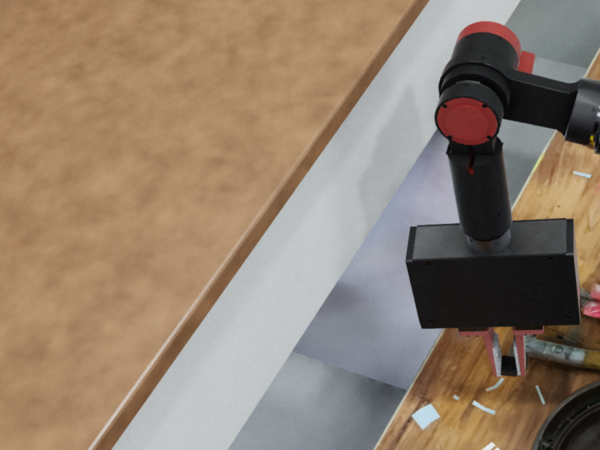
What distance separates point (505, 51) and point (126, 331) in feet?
1.21

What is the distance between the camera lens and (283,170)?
0.90 meters

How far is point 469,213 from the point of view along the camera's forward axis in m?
0.96

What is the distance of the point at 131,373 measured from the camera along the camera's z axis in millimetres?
809

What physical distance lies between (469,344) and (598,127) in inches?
13.65

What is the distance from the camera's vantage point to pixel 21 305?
34.08 inches

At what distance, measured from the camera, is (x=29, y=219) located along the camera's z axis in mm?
919

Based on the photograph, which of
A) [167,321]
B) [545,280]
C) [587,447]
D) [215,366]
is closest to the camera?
[167,321]

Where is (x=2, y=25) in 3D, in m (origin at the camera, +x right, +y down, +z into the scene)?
(-0.270, -0.181, 1.079)

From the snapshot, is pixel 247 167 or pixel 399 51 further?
pixel 399 51

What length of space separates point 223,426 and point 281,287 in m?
0.12

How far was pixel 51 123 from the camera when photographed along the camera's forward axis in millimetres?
983

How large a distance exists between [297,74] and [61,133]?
0.20 m

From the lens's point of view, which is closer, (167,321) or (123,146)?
(167,321)

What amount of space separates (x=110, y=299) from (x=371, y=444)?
867 mm

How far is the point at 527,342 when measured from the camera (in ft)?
3.81

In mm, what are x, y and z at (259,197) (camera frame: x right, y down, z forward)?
(-30, -20, 887)

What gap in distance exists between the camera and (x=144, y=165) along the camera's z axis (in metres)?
0.93

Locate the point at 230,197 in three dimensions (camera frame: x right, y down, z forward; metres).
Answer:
(-0.052, -0.021, 0.893)

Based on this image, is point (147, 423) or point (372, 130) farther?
point (372, 130)

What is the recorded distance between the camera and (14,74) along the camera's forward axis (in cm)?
103.2

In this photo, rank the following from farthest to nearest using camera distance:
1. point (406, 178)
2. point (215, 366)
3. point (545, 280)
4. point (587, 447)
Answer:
point (406, 178) → point (587, 447) → point (545, 280) → point (215, 366)

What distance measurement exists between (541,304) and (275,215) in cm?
26.9
